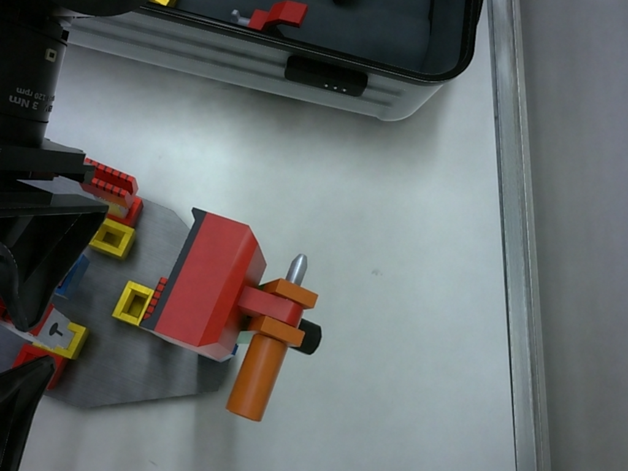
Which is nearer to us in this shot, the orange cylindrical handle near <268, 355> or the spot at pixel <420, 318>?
orange cylindrical handle near <268, 355>

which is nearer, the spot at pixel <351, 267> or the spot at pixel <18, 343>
spot at pixel <18, 343>

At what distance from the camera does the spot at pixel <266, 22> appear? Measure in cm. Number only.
54.8

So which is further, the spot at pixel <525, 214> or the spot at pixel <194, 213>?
spot at pixel <525, 214>

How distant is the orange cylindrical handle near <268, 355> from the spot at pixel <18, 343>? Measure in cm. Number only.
33.7

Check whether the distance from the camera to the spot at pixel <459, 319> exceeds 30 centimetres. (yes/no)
yes

